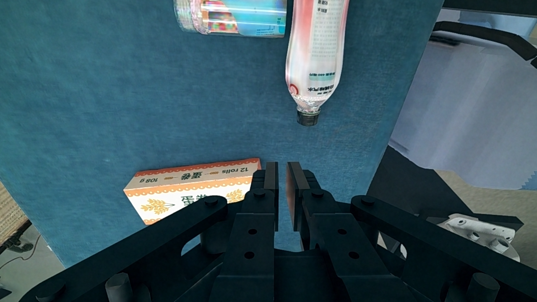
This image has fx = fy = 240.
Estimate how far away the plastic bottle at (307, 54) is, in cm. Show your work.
Actual size ≈ 6.4 cm
Edge pixels: (287, 52), (343, 58)
Size in pixels = √((343 - 287)² + (58 - 52)²) = 56 px
Distance from the camera = focal length × actual size / size in pixels = 240 × 6.4 / 56 = 27.4 cm
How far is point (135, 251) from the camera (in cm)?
6.6
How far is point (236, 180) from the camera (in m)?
0.376
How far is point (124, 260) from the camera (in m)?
0.063
